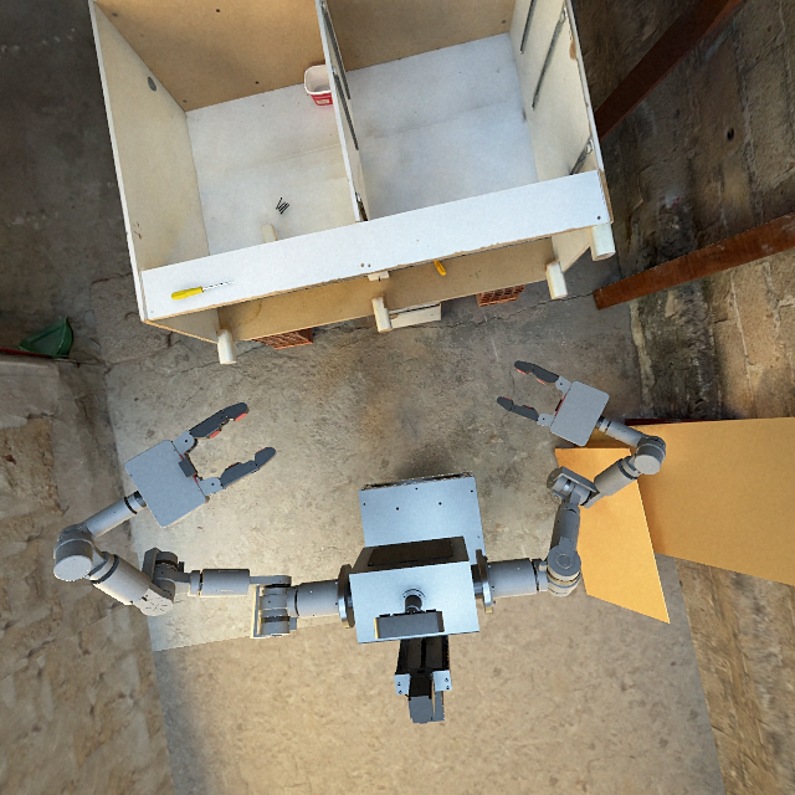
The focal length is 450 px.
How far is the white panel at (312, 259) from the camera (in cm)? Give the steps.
Real span ≈ 124.4 cm
Edge pixels: (145, 296), (602, 196)
Span in pixels = √((602 − 145)² + (296 − 196)²) = 468 px
Depth = focal length × real span ÷ span in pixels = 450 × 124.4 ÷ 468 = 119.6 cm
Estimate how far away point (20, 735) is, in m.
1.785
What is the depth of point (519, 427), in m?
2.358
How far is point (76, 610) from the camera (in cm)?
214.8
